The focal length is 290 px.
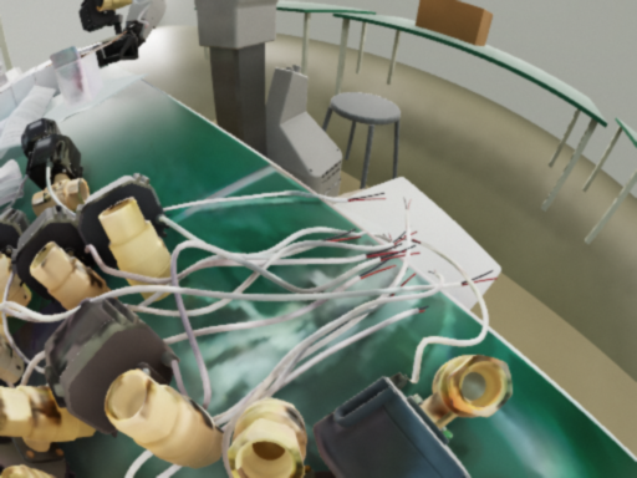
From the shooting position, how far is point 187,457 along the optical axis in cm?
9.5

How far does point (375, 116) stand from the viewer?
111.7 centimetres

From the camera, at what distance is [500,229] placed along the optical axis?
4.623 ft

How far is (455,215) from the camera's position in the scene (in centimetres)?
144.5

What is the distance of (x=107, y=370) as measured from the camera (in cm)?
10.5

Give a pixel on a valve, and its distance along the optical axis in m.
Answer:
(83, 354), 0.098 m

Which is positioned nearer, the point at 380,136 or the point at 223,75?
the point at 223,75

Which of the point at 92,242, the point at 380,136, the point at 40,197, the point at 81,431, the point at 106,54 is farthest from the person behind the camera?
the point at 380,136

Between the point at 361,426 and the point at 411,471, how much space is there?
0.092 ft

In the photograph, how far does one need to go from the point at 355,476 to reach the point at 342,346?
88 millimetres

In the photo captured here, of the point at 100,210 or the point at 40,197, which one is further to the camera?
the point at 40,197

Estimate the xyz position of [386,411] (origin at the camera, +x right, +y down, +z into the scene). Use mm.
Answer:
(26, 67, 98)

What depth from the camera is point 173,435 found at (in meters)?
0.089

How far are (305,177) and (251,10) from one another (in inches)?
22.72

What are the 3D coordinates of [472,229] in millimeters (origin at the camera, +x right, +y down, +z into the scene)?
(803, -49, 1386)

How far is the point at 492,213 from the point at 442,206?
1.110 feet

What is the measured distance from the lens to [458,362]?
0.400 ft

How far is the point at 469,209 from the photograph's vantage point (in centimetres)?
149.3
